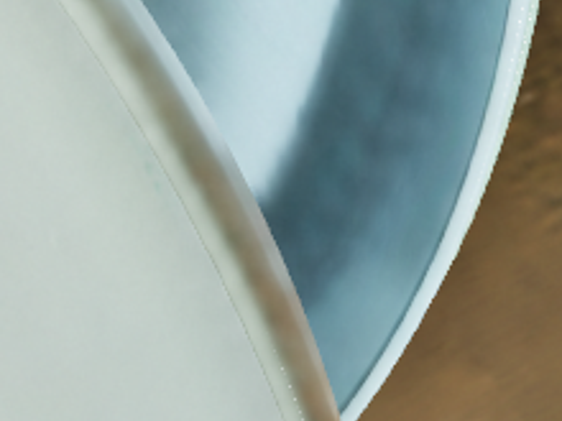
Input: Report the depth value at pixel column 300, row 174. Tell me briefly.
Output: 140 millimeters, roughly.
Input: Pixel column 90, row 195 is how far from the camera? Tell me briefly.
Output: 100 millimeters.
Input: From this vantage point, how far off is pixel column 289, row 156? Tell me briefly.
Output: Somewhere near 140 millimeters.
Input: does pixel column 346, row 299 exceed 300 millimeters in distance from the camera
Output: No
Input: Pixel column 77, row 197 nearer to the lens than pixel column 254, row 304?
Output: No
